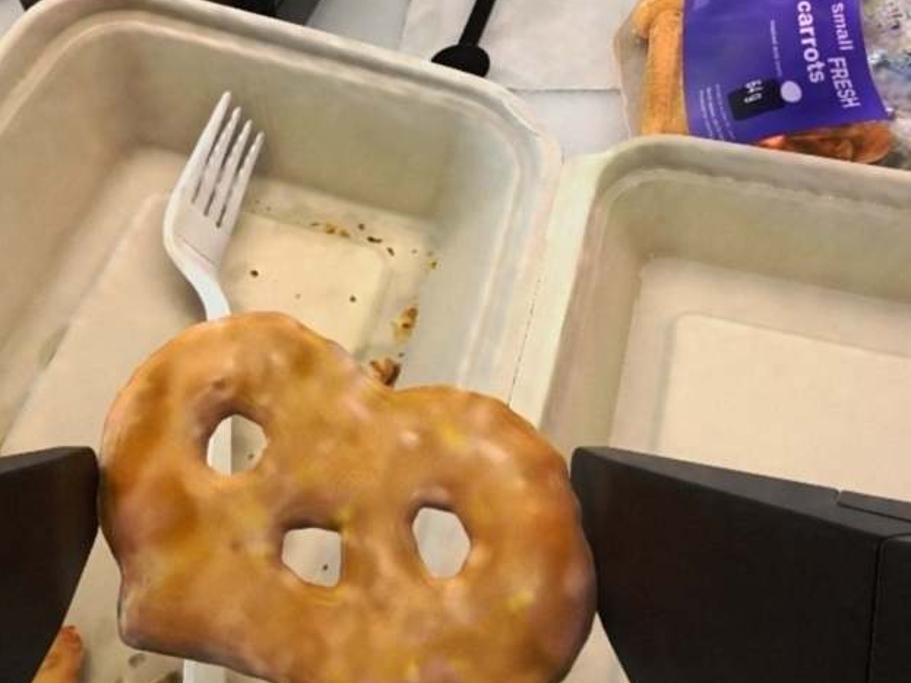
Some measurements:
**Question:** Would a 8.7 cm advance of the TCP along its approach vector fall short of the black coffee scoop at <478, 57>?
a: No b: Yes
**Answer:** b

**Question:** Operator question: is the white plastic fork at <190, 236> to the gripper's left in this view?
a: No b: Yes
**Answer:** b

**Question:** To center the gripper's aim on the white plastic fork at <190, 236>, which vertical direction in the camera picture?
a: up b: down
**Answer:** a

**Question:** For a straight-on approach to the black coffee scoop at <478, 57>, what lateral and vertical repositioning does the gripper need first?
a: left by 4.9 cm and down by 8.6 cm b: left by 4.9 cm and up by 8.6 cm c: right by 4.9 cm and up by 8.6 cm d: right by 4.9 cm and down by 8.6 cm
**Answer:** c

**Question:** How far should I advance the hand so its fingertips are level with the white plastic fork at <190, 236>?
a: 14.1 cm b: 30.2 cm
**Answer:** a

